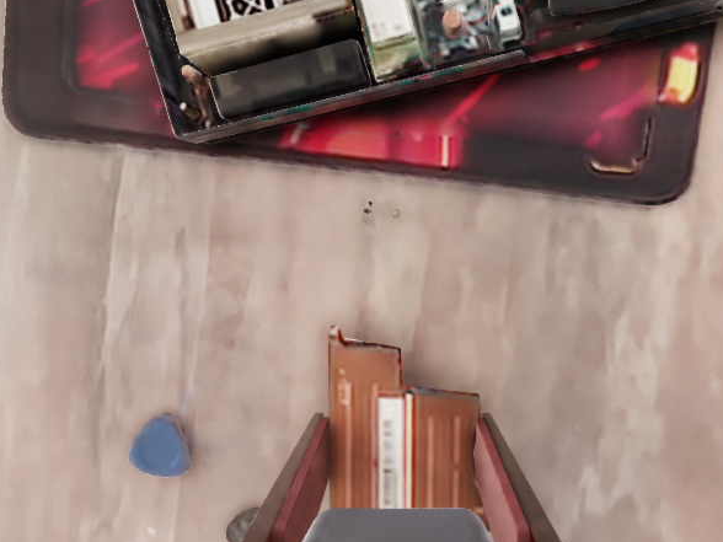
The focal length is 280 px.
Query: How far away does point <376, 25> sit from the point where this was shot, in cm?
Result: The camera is 9.6 centimeters from point <376, 25>.
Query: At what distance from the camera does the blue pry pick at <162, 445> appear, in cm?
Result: It's roughly 16.2 centimeters from the lens.
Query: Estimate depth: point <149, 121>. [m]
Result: Looks like 0.137 meters.
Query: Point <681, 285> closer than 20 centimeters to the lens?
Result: yes
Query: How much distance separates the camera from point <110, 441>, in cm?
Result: Approximately 16.9 centimeters.
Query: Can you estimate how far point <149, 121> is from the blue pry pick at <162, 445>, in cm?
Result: About 15.3 centimeters.
